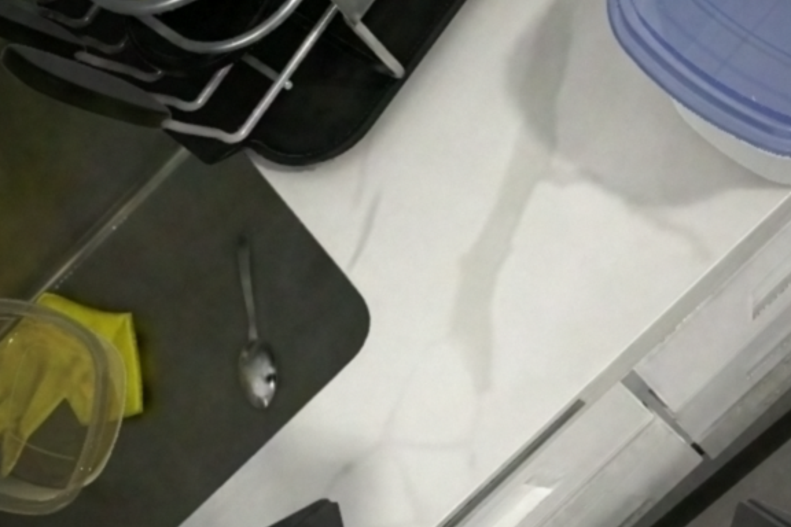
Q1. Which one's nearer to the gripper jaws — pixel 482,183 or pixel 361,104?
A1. pixel 482,183

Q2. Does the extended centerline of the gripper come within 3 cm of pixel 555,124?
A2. no

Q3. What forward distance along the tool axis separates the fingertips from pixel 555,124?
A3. 25.0 cm

